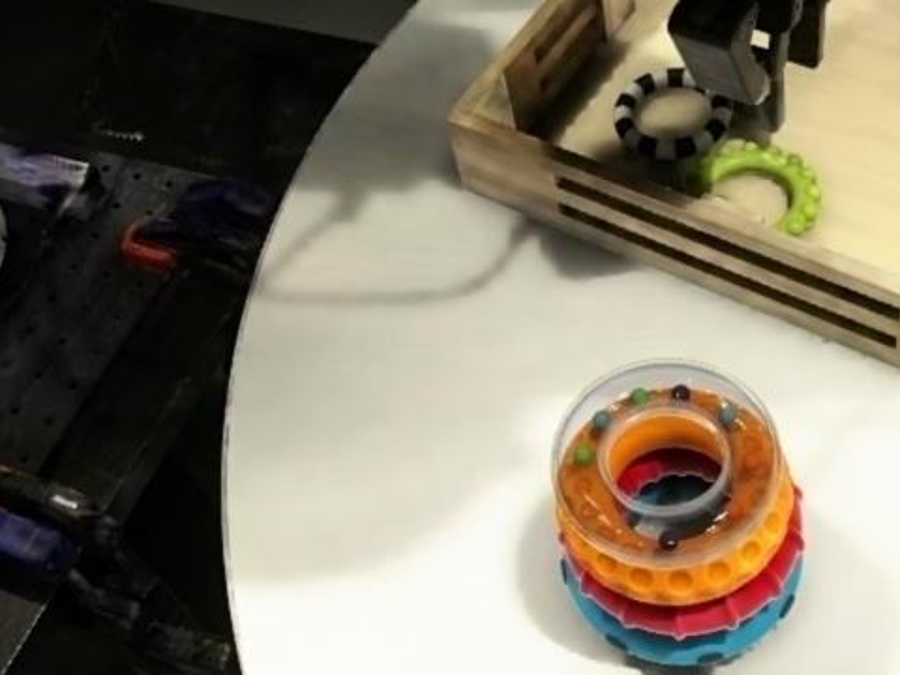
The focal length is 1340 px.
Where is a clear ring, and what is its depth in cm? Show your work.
Location: (619, 524)
Opposite edges: (551, 464), (783, 464)
Size in pixels = 783 − 551 = 232 px
Physical size ≈ 8.2 cm
Distance = focal length × physical size ÷ size in pixels = 1340 × 8.2 ÷ 232 = 47.4 cm
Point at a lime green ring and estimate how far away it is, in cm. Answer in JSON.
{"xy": [704, 180], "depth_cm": 65.9}
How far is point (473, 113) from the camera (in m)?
0.654
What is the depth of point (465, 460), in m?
0.603
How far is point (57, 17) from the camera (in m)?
0.997
